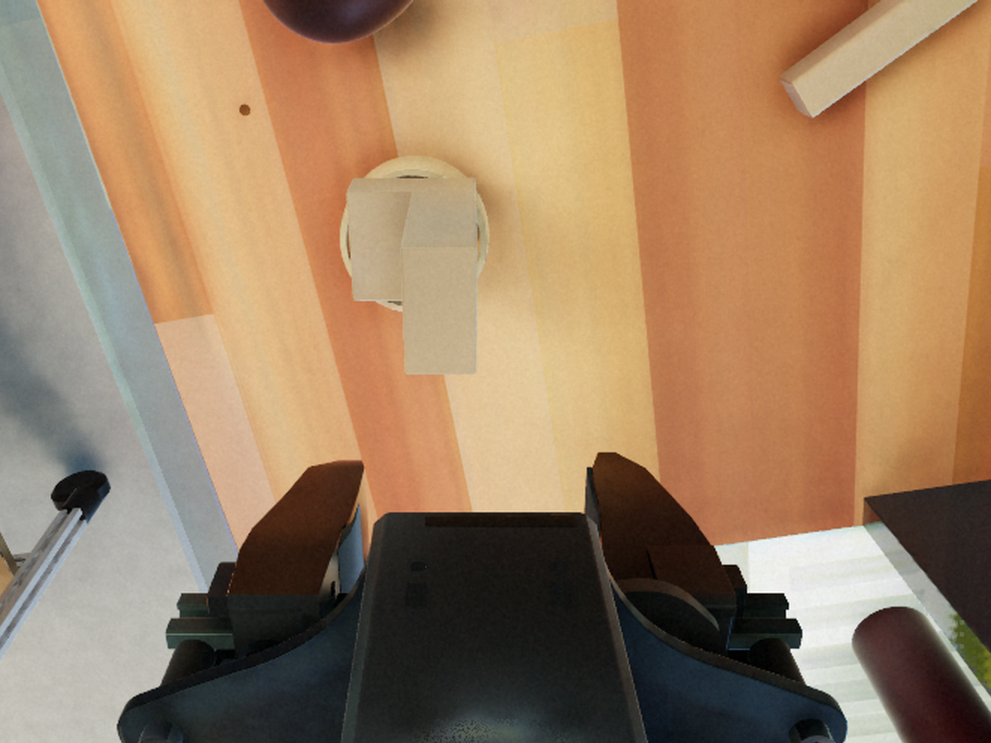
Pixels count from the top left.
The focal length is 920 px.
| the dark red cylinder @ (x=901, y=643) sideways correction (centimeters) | right by 13.9 |
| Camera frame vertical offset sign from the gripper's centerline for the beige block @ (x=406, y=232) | up |
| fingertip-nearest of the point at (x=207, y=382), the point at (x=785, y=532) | point at (x=207, y=382) |
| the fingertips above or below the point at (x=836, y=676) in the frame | above |
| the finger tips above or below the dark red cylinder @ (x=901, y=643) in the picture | above |
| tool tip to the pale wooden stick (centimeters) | 15.0 |
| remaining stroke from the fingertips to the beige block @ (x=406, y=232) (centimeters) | 2.3 |
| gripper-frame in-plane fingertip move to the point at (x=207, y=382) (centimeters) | left by 7.8 and down by 1.5 |
